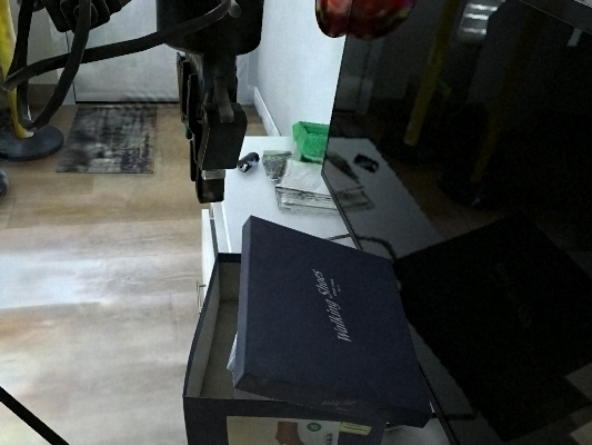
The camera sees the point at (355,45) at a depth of 1117 mm.
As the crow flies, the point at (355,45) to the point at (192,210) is 1384 mm.
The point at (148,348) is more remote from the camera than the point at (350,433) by 953 mm.
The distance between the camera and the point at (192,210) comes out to 2337 mm.
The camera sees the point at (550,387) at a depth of 575 mm.
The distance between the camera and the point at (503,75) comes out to 644 mm.
